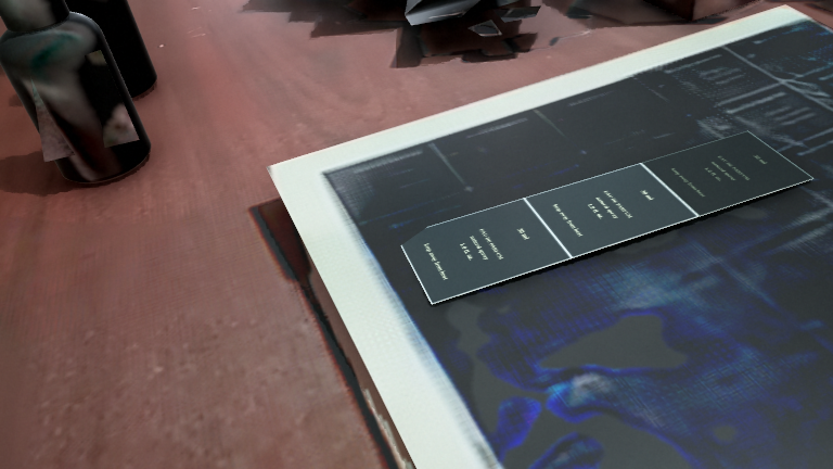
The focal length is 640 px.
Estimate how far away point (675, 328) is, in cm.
16.1
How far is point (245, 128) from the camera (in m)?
0.27
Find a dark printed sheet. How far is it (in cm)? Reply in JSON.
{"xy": [648, 207], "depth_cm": 19.2}
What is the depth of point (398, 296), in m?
0.17
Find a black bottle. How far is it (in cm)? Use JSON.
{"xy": [62, 85], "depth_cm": 22.2}
